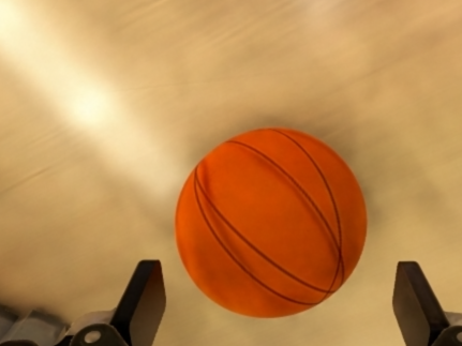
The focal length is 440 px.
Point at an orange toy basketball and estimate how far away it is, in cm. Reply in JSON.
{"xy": [252, 213], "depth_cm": 16.9}
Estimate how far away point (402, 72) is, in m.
0.219
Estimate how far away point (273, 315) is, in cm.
19.2
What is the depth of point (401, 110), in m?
0.228
